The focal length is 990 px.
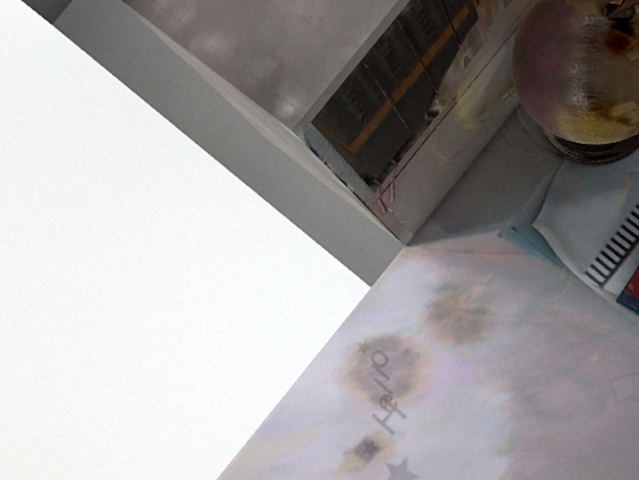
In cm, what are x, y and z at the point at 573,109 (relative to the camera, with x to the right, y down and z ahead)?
(28.2, -14.5, 108.4)

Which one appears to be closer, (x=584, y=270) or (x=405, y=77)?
(x=405, y=77)

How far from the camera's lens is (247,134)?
230.3cm

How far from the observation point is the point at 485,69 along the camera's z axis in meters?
1.189

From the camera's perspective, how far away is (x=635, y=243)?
1.246m

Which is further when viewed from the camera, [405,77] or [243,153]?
[243,153]

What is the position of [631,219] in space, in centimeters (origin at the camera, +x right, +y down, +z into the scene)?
(39.8, -2.7, 125.5)

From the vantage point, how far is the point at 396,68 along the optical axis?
103.5cm

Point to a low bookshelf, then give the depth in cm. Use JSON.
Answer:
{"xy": [488, 94], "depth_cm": 124.2}

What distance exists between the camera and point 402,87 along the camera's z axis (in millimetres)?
1072

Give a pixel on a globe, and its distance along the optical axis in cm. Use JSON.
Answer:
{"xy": [623, 39], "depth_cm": 104.6}

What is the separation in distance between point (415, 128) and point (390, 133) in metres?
0.053

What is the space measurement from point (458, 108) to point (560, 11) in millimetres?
180

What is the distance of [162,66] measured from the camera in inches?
95.66

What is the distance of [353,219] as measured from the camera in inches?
85.12

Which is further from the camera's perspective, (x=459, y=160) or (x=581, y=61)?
(x=459, y=160)

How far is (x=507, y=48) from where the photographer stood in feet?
3.931

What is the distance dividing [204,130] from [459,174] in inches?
44.11

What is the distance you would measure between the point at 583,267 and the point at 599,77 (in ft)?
0.965
